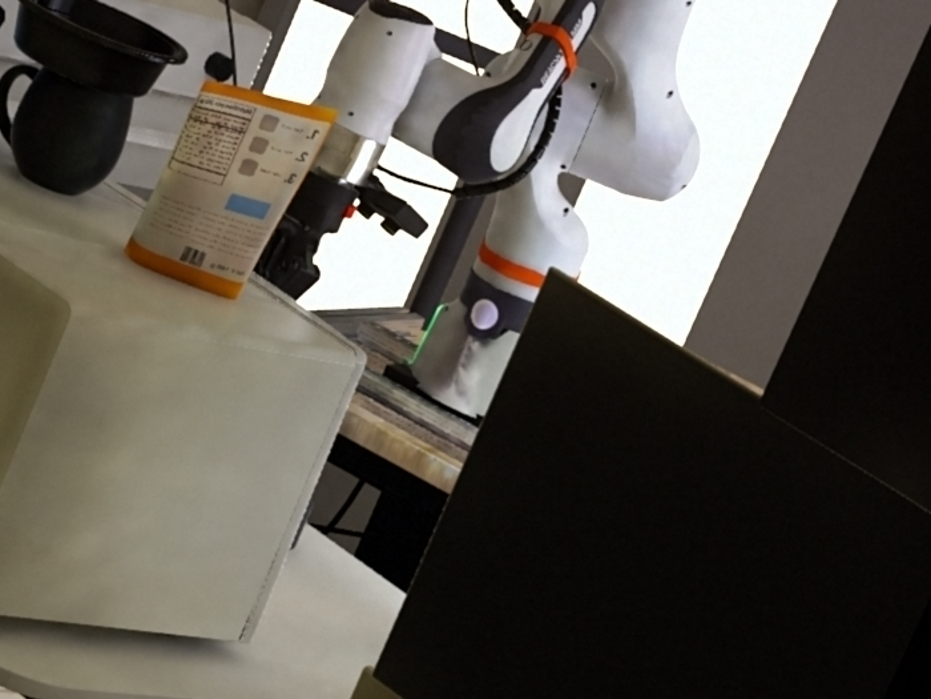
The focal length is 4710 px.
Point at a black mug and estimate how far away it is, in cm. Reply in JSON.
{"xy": [53, 124], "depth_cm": 435.5}
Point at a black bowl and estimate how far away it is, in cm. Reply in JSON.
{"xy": [101, 49], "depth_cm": 432.7}
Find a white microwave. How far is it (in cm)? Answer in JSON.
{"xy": [17, 433], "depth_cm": 404.4}
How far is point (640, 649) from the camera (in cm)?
355.5
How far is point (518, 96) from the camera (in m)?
4.673
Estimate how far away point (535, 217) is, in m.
5.109
